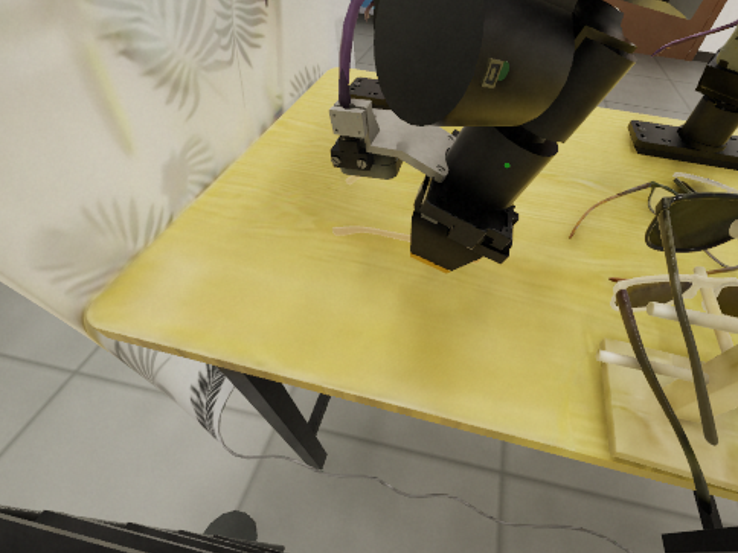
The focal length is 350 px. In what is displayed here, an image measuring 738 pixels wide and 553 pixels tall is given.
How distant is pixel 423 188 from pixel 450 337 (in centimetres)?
14.1

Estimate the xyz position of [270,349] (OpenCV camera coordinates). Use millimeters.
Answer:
(-73, 57, 311)

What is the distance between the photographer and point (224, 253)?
1.251 feet

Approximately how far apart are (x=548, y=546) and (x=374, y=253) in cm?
86.1

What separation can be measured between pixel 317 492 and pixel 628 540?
29.10 inches

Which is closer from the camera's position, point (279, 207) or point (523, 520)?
point (279, 207)

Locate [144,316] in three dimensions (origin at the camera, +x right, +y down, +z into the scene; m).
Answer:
(-0.182, 0.030, 0.343)

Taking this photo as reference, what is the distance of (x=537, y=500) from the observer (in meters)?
0.82

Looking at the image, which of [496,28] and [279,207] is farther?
[279,207]

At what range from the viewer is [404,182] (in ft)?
1.44

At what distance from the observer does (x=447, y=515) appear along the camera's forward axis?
0.84 meters

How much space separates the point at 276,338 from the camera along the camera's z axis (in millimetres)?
317

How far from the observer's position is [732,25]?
1.095 ft

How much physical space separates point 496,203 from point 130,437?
114.4cm

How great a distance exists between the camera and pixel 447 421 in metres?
0.27

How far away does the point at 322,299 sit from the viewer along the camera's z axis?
337 mm

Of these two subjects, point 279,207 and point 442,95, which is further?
point 279,207

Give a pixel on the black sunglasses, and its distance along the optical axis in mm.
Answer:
(700, 212), 183 mm
